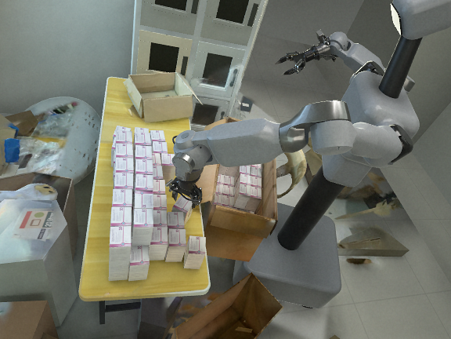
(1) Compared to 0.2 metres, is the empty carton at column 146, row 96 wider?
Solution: yes
